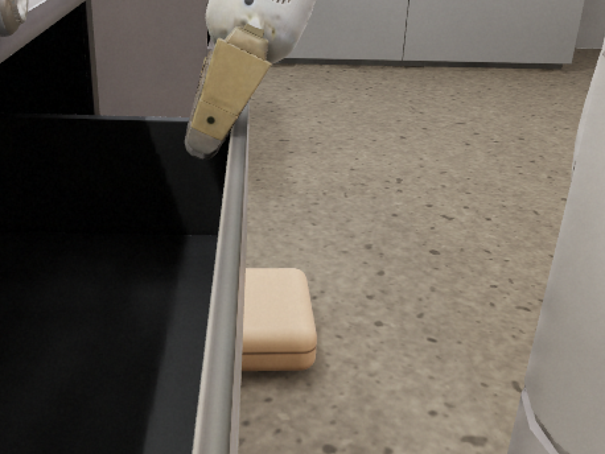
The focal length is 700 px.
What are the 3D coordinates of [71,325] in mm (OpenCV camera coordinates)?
(-177, 74, 536)

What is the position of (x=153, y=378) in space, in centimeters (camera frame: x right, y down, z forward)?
(-10.3, 10.3, 48.7)

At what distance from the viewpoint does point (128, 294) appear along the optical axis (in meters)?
0.576

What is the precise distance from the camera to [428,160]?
8.023 feet

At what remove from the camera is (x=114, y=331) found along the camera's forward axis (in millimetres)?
531

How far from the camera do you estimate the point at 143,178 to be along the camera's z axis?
0.643m

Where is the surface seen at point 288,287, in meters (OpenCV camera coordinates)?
(-0.031, 0.124, 1.486)

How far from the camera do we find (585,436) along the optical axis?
1.245 feet

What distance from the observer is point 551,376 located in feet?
1.309

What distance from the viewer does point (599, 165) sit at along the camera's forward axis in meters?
0.342

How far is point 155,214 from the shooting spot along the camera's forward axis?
2.166 feet

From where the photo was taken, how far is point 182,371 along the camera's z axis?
0.495 meters
